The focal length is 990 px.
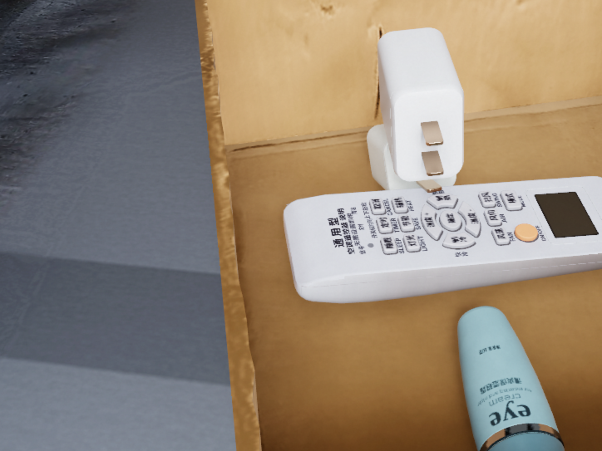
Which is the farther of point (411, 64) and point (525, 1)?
point (525, 1)

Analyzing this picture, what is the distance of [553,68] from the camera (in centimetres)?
44.9

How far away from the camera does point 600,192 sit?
39.2 centimetres

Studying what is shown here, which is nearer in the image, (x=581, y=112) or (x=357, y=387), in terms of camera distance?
(x=357, y=387)

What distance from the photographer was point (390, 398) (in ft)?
1.113

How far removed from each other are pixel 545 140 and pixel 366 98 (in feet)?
0.270

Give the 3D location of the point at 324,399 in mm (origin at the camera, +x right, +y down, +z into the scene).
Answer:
(8, 60, 341)

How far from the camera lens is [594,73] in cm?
45.4

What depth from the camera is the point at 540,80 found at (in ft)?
1.486

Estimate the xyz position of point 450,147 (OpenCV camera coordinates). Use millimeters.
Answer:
(54, -28, 357)

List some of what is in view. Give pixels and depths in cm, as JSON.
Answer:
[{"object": "white air conditioner remote", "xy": [431, 227], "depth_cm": 37.1}, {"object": "white charger block", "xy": [427, 110], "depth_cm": 34.7}, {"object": "light blue cosmetic bottle", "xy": [486, 358], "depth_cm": 31.8}]

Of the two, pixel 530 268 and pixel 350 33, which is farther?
pixel 350 33

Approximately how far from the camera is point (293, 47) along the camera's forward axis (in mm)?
427

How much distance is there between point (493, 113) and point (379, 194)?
99 mm

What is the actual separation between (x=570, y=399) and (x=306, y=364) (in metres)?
0.092

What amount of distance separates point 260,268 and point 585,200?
0.431 ft

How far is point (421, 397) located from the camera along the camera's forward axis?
338mm

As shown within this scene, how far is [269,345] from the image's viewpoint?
0.361 meters
